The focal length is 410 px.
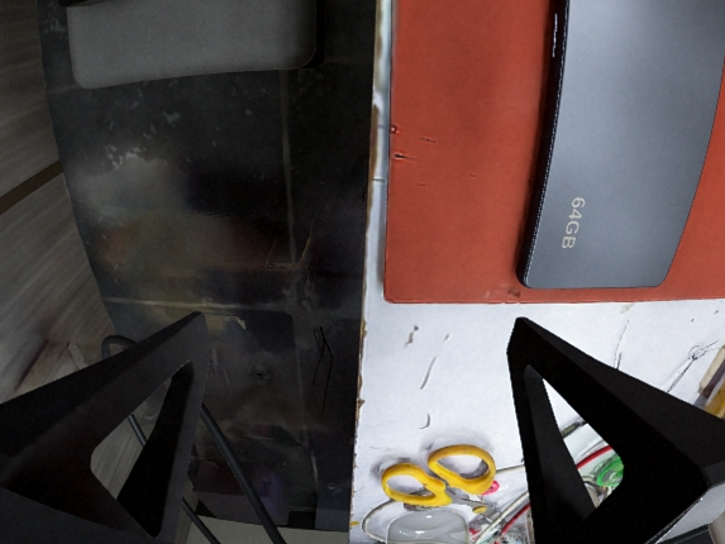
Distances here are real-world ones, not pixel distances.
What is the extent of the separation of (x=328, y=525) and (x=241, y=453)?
57.0cm

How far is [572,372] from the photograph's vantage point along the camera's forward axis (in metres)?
0.079

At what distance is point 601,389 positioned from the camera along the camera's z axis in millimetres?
68

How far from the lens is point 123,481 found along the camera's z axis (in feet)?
3.773

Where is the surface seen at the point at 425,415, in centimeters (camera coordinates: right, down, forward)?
(3.5, 7.9, 21.7)

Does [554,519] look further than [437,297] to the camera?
No

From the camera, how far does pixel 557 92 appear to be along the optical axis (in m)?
0.114

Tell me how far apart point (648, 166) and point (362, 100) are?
75.7cm

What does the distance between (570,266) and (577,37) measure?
86 millimetres

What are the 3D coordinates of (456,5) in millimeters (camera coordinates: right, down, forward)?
(30, -82, 108)

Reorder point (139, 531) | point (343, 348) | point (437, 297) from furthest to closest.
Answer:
point (343, 348) → point (437, 297) → point (139, 531)

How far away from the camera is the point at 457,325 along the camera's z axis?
18.1 cm

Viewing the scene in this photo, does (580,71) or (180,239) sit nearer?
(580,71)

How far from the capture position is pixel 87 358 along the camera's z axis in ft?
3.372

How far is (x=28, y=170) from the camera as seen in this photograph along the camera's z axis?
2.446ft

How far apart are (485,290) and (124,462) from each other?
149.6 cm

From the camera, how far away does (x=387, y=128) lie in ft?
0.438
